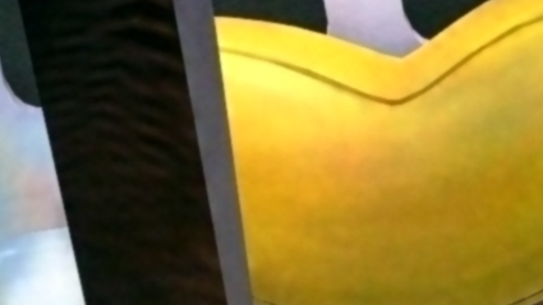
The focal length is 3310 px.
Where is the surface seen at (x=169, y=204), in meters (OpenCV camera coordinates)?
(-0.007, 0.003, 0.213)

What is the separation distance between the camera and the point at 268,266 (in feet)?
1.250

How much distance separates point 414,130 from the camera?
375 mm

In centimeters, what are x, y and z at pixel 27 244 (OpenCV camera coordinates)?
(-3.1, 1.2, 41.8)

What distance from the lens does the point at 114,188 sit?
212 mm

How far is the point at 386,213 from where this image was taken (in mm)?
374

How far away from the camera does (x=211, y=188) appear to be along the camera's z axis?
21.5 cm

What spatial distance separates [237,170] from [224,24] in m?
0.021

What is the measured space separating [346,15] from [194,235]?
0.193 metres

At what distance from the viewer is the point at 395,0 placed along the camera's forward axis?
40.4cm

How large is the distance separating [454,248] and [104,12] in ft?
0.566

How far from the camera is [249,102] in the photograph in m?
0.378

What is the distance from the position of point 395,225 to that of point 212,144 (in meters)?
0.158

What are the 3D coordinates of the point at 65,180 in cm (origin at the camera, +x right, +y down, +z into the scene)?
(-1.3, 0.2, 21.2)

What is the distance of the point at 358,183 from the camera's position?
1.230 ft

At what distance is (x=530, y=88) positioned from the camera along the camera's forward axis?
0.371 m
